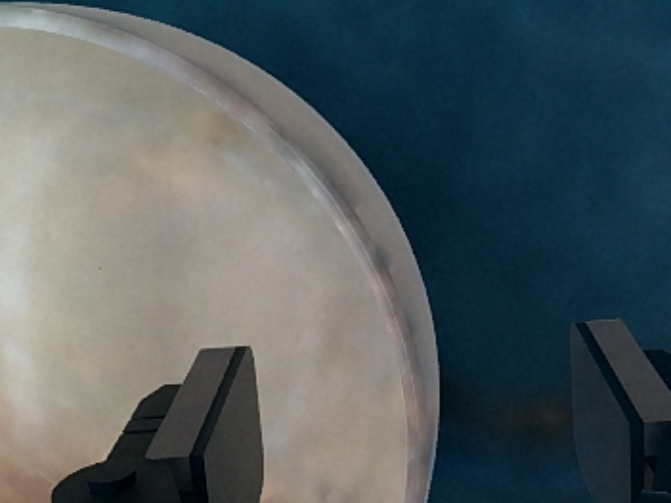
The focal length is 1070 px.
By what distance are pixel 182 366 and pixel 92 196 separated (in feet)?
0.121

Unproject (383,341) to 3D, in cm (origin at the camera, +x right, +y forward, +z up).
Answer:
(0.8, 18.8, -1.6)

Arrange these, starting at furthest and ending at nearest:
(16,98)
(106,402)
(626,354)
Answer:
1. (106,402)
2. (16,98)
3. (626,354)

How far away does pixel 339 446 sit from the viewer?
0.649 feet

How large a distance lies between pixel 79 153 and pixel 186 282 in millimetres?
31

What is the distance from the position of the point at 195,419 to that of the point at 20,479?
3.87 inches

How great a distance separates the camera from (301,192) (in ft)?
0.624

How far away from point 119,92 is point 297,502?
3.17 inches

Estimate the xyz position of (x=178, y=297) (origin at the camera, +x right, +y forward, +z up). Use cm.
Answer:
(-3.0, 20.9, -0.9)

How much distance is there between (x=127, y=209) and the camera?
206mm

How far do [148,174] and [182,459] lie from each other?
0.091m

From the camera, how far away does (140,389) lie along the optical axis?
0.216 metres

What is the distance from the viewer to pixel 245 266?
0.203 meters

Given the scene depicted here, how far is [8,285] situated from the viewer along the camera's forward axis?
8.39 inches

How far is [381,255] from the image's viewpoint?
0.467ft

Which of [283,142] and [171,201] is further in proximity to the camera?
[171,201]

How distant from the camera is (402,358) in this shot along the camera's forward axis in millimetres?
143

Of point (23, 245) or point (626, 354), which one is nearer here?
point (626, 354)

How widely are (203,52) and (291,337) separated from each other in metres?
0.072

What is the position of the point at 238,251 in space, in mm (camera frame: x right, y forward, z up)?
(-18, 203, 0)

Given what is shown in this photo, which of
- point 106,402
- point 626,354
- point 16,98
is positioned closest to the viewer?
point 626,354

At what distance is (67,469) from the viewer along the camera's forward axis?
0.216m
